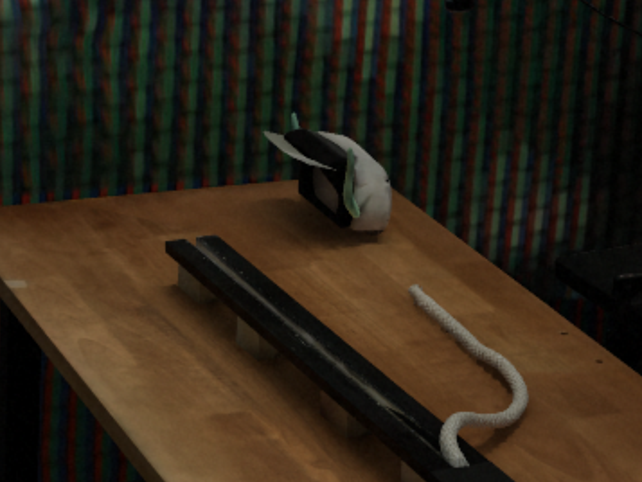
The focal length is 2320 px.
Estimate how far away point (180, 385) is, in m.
2.492
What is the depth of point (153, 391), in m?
2.476
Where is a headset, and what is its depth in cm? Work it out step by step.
Pixel: (347, 204)
Endpoints: (307, 201), (355, 143)
Span in pixels = √((355 − 307)² + (201 − 143)²) = 75 px
Actual span ≈ 10.0 cm
Distance from the camera = focal length × actual span ÷ span in pixels = 2320 × 10.0 ÷ 75 = 309.3 cm
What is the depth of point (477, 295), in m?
2.769
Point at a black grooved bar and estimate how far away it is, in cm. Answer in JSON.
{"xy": [268, 319], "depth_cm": 252.5}
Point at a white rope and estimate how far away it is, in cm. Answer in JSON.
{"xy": [520, 394], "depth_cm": 247.1}
